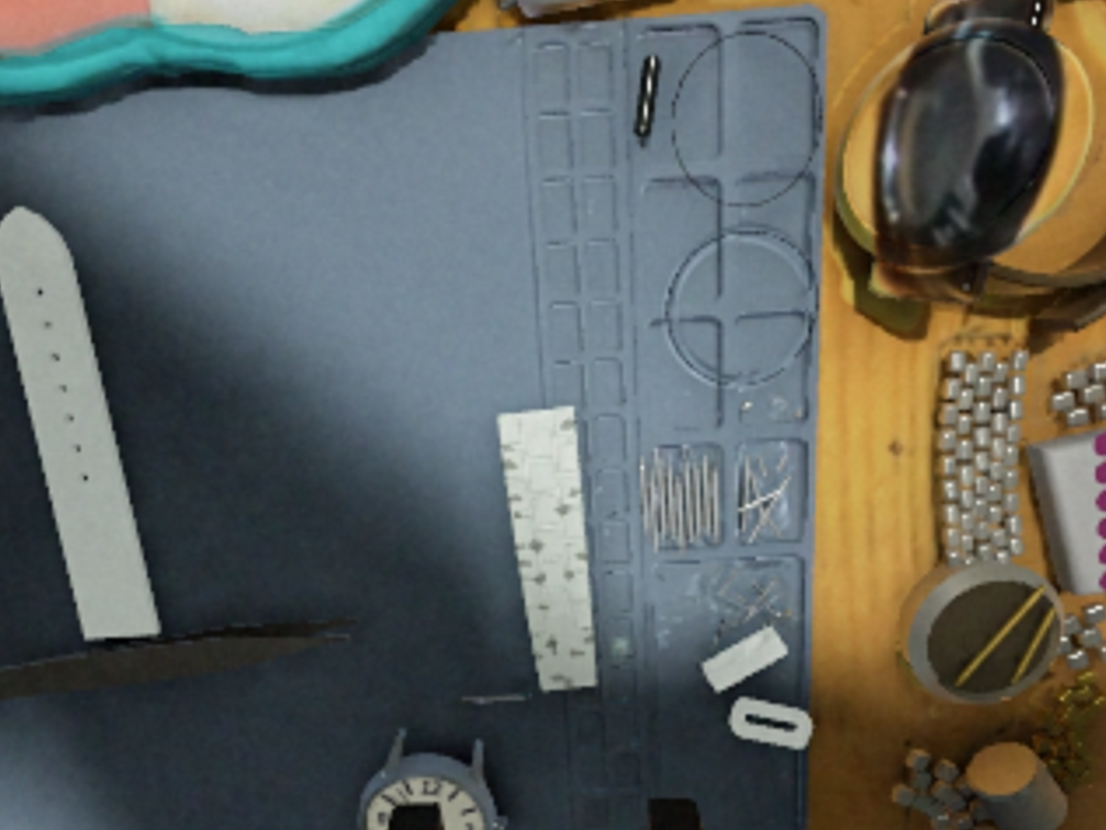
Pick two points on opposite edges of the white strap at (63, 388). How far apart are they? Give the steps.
Real size ~ 9.9 cm
Opposite edges: (20, 207), (122, 636)
Apparent size = sqrt((122 - 20)**2 + (636 - 207)**2) = 441 px
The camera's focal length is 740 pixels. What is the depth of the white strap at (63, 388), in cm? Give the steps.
Depth = focal length * real size / apparent size = 740 * 9.9 / 441 = 16.6 cm
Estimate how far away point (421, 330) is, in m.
0.167
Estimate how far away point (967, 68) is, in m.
0.136
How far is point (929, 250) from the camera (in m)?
0.143
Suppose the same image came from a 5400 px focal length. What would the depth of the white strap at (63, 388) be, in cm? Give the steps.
Depth = focal length * real size / apparent size = 5400 * 9.9 / 441 = 121.2 cm
